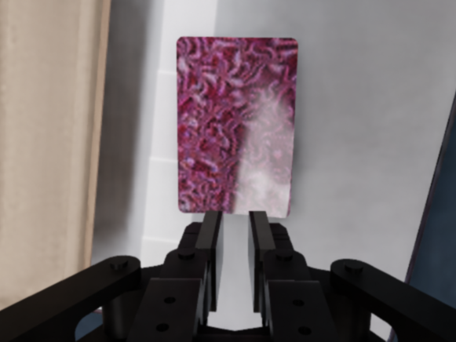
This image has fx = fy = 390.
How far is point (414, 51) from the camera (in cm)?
18.1
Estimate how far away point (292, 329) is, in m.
0.073
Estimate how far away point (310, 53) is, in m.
0.183
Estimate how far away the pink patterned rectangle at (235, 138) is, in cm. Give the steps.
Physical size ≈ 8.7 cm
Opposite edges: (234, 214), (237, 37)
Size in pixels = √((237 − 234)² + (214 − 37)²) = 177 px
Depth = focal length × physical size ÷ size in pixels = 390 × 8.7 ÷ 177 = 19.2 cm
